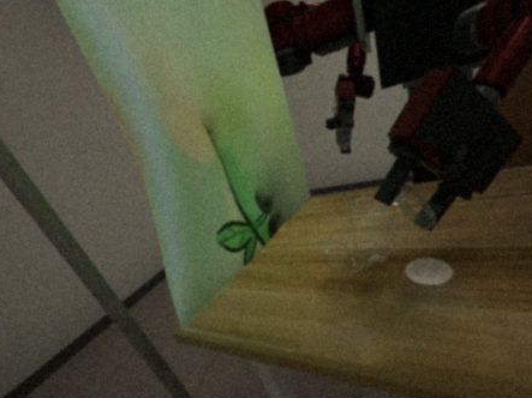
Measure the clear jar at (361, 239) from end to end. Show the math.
Actual span ≈ 16.9 cm
Endpoints: (326, 261), (426, 201)
Span in the image = √((426 − 326)² + (261 − 201)²) = 117 px
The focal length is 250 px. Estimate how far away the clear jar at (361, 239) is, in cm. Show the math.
Distance from the camera = focal length × actual span / span in the image = 250 × 16.9 / 117 = 36.1 cm
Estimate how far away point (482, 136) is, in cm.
29.7
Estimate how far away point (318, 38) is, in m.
0.70
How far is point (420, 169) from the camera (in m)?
0.73
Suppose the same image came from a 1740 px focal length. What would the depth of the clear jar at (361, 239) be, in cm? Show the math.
Distance from the camera = focal length × actual span / span in the image = 1740 × 16.9 / 117 = 251.3 cm
